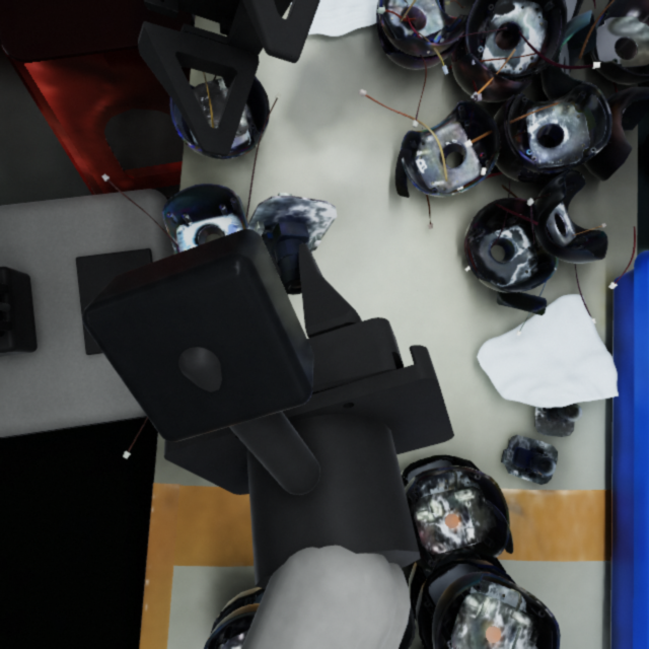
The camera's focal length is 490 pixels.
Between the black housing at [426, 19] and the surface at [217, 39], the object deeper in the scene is the black housing at [426, 19].
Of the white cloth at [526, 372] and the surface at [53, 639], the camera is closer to the white cloth at [526, 372].
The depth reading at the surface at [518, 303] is 439 mm.
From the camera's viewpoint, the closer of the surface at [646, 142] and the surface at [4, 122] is the surface at [646, 142].
